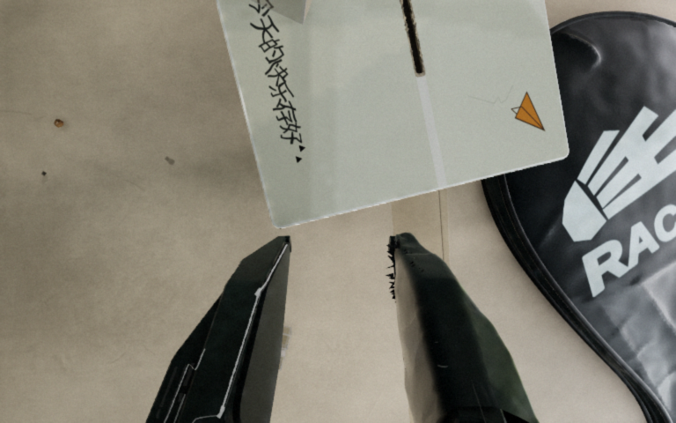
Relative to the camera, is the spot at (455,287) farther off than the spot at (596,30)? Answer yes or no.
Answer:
no
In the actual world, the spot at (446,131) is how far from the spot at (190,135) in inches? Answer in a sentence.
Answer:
It comes to 7.6 inches.
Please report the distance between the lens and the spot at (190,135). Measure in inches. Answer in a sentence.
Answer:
Its depth is about 9.6 inches.
